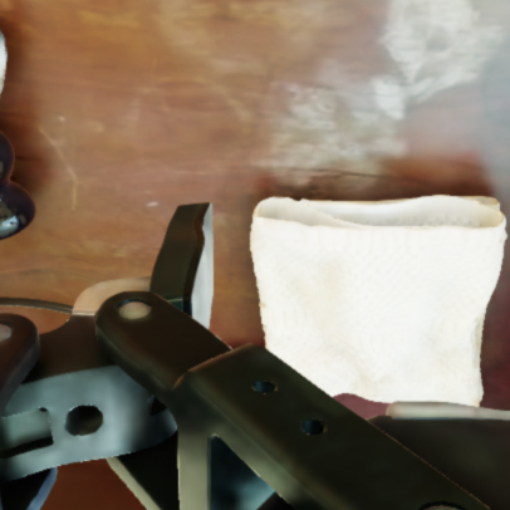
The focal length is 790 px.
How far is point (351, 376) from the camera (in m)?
0.439
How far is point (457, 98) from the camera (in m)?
0.353
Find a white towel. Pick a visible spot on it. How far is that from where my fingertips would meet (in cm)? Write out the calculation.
Where the fingertips would meet: pixel (414, 225), depth ≈ 17.4 cm
White towel: pixel (408, 317), depth ≈ 38.4 cm
Ahead = object depth - fingertip depth = 38.4 - 17.4 = 21.0 cm
Right of the fingertips ≈ 2.8 cm
Down from the fingertips ≈ 5.6 cm
Total distance = sqrt(ahead^2 + right^2 + down^2) = sqrt(21.0^2 + 2.8^2 + 5.6^2) = 21.9 cm
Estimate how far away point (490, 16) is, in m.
0.329
